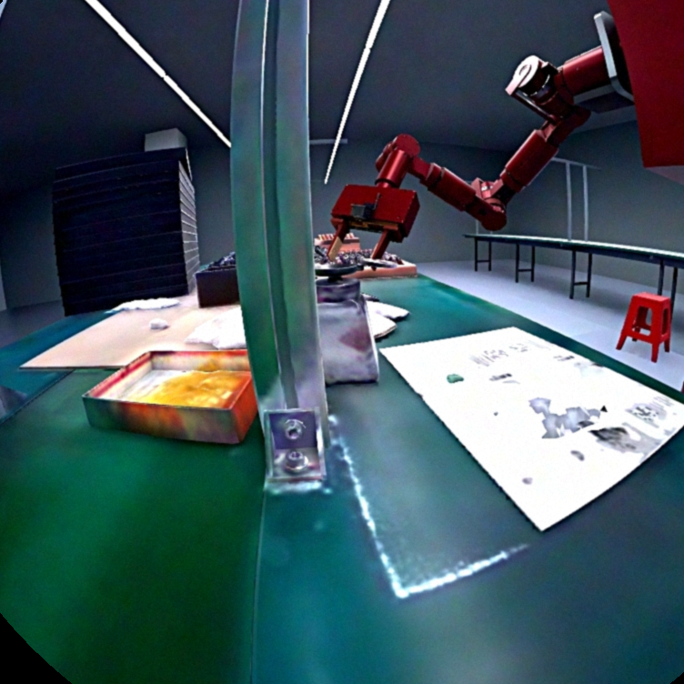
### From the camera, how far is the aluminium post at pixel column 276, row 347?
7.4 inches

### From the camera, how far is the point at column 628, row 545?
3.6 inches

### From the camera, how far is the stained white paper at pixel column 561, row 467?
6.1 inches

### From the camera, how far is the point at column 328, row 284?
11.1 inches

### From the camera, how far is the point at column 531, row 83?
15.8 inches

### From the camera, how far is the point at column 142, row 286?
29.5 inches

